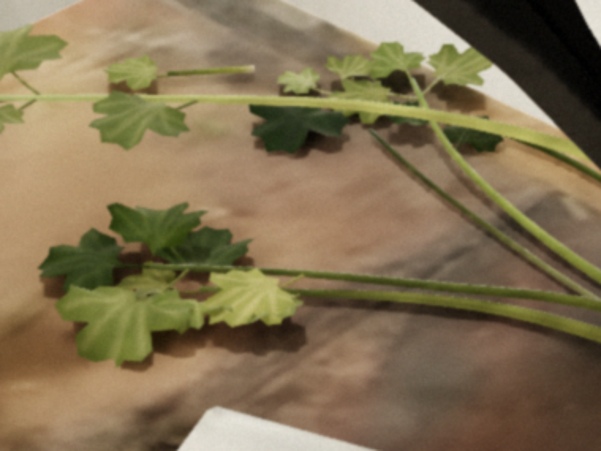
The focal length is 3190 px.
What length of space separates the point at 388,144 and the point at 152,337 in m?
0.083

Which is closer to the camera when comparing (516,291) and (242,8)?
(516,291)

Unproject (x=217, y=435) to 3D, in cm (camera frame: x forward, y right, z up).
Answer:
(59.9, -1.6, -4.0)

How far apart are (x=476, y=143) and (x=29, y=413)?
13.0 cm

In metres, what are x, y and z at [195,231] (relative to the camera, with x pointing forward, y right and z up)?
(0.666, -0.022, -0.001)

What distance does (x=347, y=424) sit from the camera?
611 mm

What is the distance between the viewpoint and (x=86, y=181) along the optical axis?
686 millimetres

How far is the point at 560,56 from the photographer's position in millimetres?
584

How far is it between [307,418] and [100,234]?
71 mm

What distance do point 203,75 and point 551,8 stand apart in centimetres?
14.7

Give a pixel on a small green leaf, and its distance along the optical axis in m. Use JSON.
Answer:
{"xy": [138, 70], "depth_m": 0.719}

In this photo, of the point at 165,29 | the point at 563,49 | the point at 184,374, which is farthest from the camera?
the point at 165,29

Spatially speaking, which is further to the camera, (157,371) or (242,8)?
(242,8)

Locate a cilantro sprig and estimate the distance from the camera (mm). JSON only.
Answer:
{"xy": [0, 54], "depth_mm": 624}

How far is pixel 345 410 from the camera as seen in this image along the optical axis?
0.615 meters

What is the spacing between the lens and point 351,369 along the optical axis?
0.626 m

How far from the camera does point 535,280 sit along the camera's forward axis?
0.650m

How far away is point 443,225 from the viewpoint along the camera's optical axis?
0.668m

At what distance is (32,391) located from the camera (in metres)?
0.623
